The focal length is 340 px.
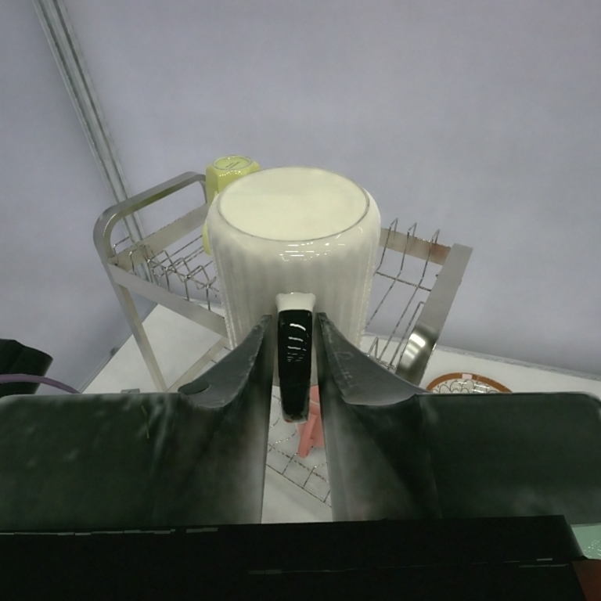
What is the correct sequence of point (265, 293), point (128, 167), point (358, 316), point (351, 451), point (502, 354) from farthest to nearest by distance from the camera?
point (502, 354) → point (128, 167) → point (358, 316) → point (265, 293) → point (351, 451)

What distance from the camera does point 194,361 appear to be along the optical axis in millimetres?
762

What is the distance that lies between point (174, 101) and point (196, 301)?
498 millimetres

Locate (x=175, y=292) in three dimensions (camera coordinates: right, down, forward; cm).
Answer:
(-36.1, -2.4, 97.9)

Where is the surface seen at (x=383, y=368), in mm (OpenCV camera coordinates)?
(22, 18, 89)

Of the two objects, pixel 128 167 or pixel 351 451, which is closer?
pixel 351 451

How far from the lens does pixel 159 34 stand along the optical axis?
22.05 inches

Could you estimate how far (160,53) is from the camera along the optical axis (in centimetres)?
57.9

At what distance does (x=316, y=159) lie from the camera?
2.054 feet

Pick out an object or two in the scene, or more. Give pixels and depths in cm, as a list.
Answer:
- silver dish rack (120,282): 42.0 cm

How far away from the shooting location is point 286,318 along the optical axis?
14.1cm

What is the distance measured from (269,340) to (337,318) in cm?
4.0

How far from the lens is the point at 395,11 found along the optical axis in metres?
0.467

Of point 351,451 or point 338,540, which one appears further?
point 351,451

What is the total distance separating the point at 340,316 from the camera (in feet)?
0.548

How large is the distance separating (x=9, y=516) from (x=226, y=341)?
714 millimetres

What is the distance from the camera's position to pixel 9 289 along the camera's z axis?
1.945 ft

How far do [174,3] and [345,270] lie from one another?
628 millimetres
